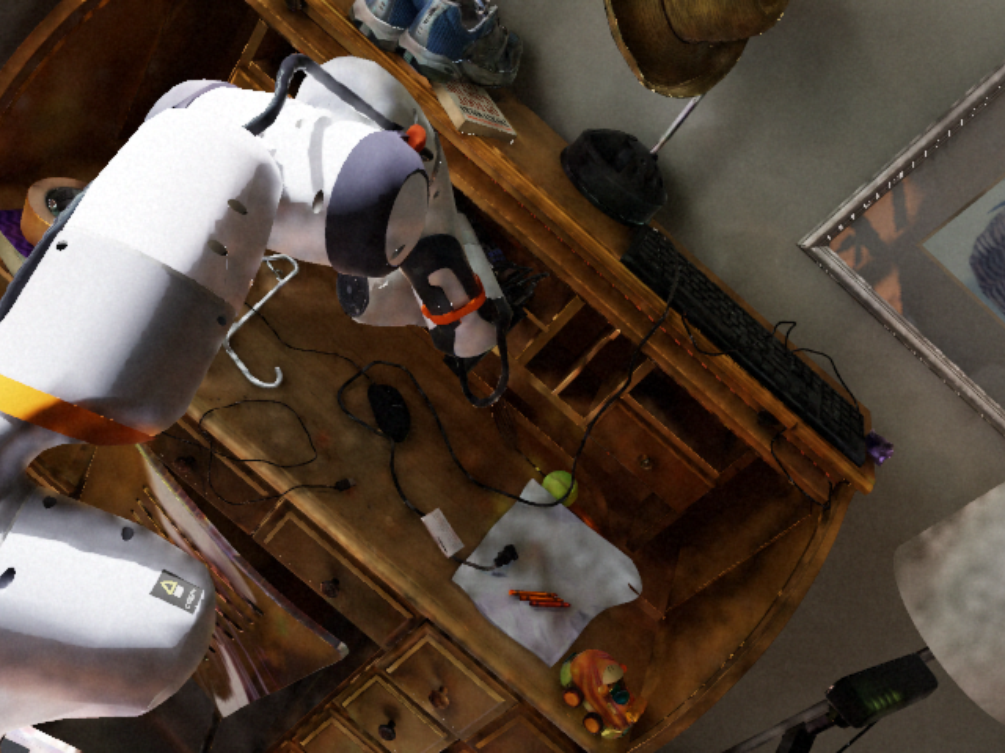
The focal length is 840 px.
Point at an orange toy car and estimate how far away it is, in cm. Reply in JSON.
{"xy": [594, 676], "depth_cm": 116.2}
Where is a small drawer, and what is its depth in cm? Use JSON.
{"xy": [682, 487], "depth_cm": 133.5}
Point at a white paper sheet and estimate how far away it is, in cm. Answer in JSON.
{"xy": [558, 540], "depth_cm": 137.5}
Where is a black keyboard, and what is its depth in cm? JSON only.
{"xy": [829, 403], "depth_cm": 124.4}
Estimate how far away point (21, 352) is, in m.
0.448
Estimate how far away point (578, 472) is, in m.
1.527
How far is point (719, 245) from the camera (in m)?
1.398
